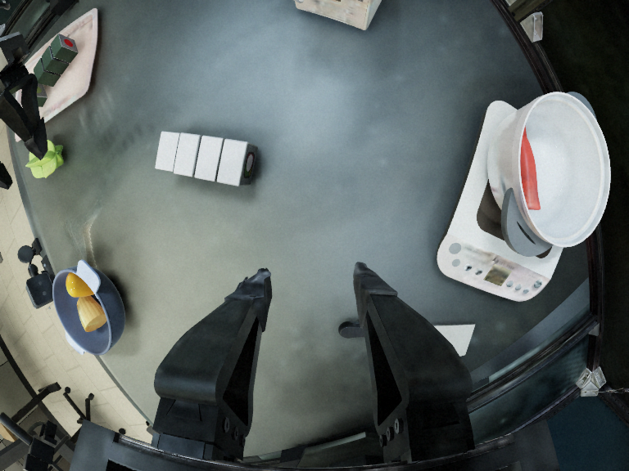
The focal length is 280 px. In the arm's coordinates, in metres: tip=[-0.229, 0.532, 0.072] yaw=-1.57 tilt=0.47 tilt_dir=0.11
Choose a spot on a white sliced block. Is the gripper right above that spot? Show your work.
White sliced block: pixel (190, 146)
Where the gripper would land: (320, 226)
Gap right in the picture ≈ -0.113 m
Gap up in the picture ≈ 0.077 m
Picture right, in the arm's axes = (cos(yaw), sin(yaw)) = (cos(-1.57), sin(-1.57)) = (0.001, -1.000)
Picture up, in the arm's axes = (-sin(yaw), cos(yaw)) = (1.000, 0.001)
Move = gap right × picture right + gap up × picture up = -0.113 × (0.001, -1.000) + 0.077 × (1.000, 0.001) = (0.077, 0.113) m
Goal = tip + move = (-0.229, 0.532) + (0.077, 0.113) = (-0.152, 0.645) m
Distance to move = √(0.077² + 0.113²) = 0.137 m
Lined up (within 0.02 m)? 0.137 ≥ 0.02, so no
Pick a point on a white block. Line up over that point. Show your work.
White block: pixel (166, 137)
Where the gripper would land: (320, 226)
Gap right in the picture ≈ -0.139 m
Gap up in the picture ≈ 0.088 m
Picture right, in the arm's axes = (cos(yaw), sin(yaw)) = (cos(-1.57), sin(-1.57)) = (0.001, -1.000)
Picture up, in the arm's axes = (-sin(yaw), cos(yaw)) = (1.000, 0.001)
Move = gap right × picture right + gap up × picture up = -0.139 × (0.001, -1.000) + 0.088 × (1.000, 0.001) = (0.088, 0.139) m
Goal = tip + move = (-0.229, 0.532) + (0.088, 0.139) = (-0.141, 0.671) m
Distance to move = √(0.088² + 0.139²) = 0.165 m
Lined up before the move (within 0.02 m)? 0.165 ≥ 0.02, so no
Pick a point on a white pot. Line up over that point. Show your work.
White pot: pixel (571, 181)
Where the gripper would land: (320, 226)
Gap right in the picture ≈ 0.256 m
Gap up in the picture ≈ 0.060 m
Picture right, in the arm's axes = (cos(yaw), sin(yaw)) = (cos(-1.57), sin(-1.57)) = (0.001, -1.000)
Picture up, in the arm's axes = (-sin(yaw), cos(yaw)) = (1.000, 0.001)
Move = gap right × picture right + gap up × picture up = 0.256 × (0.001, -1.000) + 0.060 × (1.000, 0.001) = (0.060, -0.256) m
Goal = tip + move = (-0.229, 0.532) + (0.060, -0.256) = (-0.169, 0.276) m
Distance to move = √(0.060² + (-0.256)²) = 0.263 m
Lined up before the move (within 0.02 m)? 0.263 ≥ 0.02, so no
